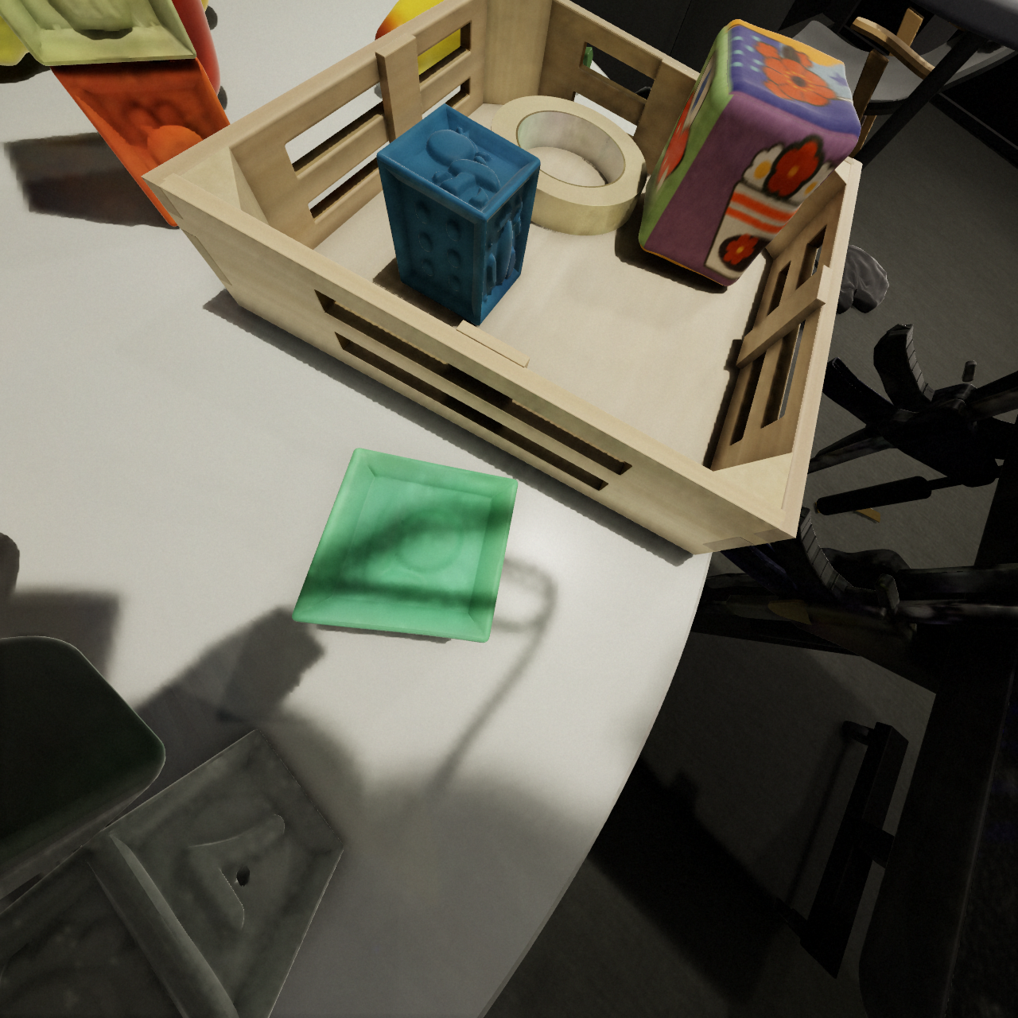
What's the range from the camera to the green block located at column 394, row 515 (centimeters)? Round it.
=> 9 cm
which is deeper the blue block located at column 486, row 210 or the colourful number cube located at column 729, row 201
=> the colourful number cube
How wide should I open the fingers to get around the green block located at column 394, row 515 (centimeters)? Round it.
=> 5 cm
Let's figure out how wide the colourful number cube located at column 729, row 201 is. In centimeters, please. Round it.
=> 10 cm
